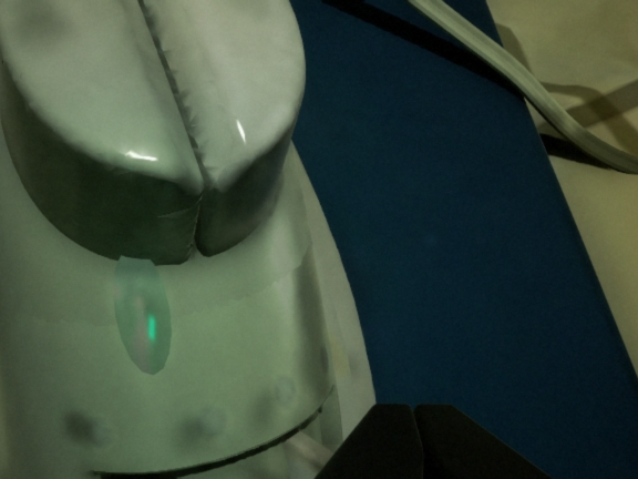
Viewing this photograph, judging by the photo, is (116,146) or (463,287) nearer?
(116,146)

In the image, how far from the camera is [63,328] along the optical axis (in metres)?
0.093

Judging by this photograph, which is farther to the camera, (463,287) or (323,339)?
(463,287)

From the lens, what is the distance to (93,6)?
0.277 feet

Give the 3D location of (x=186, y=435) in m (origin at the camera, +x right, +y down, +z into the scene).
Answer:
(-0.012, 0.018, 0.093)

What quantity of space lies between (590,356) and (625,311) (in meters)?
0.037

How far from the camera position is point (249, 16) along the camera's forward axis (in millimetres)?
89

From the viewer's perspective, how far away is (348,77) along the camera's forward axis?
26.4 cm

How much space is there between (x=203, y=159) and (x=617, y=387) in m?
0.167

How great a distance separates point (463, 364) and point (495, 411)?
0.041 feet

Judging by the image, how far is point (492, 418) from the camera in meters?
0.214

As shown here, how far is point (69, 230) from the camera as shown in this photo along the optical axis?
3.55 inches

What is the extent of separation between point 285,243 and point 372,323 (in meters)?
0.125

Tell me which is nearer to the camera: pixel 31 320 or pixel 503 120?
pixel 31 320

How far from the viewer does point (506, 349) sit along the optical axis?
8.85 inches

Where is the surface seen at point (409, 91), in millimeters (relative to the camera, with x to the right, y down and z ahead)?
(24, -40, 266)

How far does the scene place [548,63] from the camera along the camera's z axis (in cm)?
33.5
